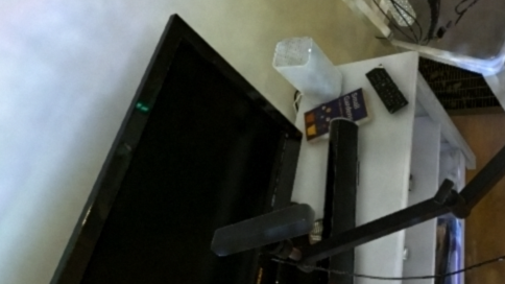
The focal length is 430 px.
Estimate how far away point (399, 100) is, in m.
1.11
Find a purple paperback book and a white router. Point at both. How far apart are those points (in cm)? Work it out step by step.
Purple paperback book: at (357, 107), depth ≈ 117.5 cm
White router: at (305, 77), depth ≈ 119.7 cm
Gap in the image plane ≈ 16.0 cm
Depth gap = 119.7 - 117.5 = 2.2 cm
Distance = √(gap in the image plane² + depth gap²) = √(16.0² + 2.2²) = 16.2 cm
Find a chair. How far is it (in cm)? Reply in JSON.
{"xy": [371, 18], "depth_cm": 147.0}
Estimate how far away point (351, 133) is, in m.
1.10
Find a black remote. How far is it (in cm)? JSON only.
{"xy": [384, 78], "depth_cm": 117.8}
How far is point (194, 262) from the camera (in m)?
0.84
